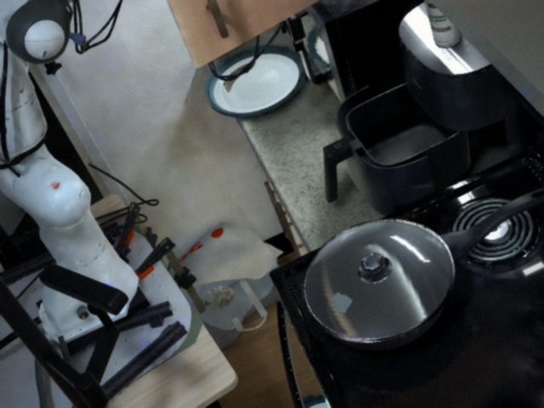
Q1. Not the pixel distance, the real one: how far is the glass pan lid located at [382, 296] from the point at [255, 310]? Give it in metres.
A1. Approx. 1.39 m.

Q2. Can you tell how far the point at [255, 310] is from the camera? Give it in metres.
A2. Approx. 2.91 m.

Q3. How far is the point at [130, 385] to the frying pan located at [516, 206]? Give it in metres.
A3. Approx. 0.83 m.

